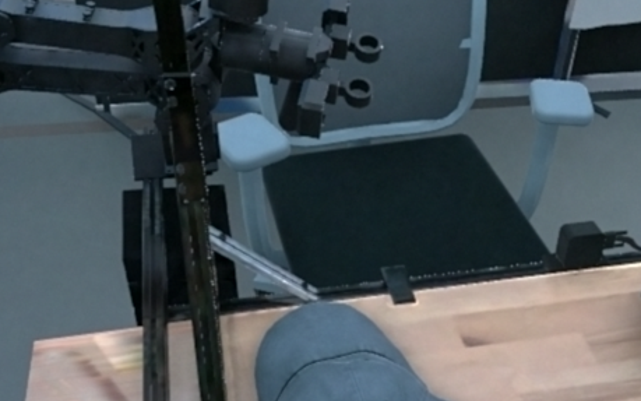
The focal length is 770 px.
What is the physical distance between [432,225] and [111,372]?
820 mm

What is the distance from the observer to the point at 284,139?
4.202 ft

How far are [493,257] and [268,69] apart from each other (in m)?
0.677

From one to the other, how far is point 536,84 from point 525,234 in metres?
0.282

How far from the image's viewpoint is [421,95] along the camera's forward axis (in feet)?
5.377

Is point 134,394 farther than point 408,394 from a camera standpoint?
Yes

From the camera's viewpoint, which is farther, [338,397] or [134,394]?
[134,394]

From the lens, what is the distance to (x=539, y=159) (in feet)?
4.893

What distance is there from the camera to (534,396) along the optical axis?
0.735m

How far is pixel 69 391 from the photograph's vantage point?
75.0cm

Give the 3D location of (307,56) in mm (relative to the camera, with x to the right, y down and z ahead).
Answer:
(-13, -159, 862)

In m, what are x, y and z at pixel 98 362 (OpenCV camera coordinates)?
(-0.219, 0.161, 0.777)

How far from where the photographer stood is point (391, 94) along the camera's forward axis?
162.6 cm

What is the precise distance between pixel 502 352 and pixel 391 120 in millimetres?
956

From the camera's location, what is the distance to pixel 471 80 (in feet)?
5.270

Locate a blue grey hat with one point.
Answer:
[355,387]

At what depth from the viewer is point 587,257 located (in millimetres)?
864

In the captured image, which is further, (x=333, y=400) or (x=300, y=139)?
(x=300, y=139)
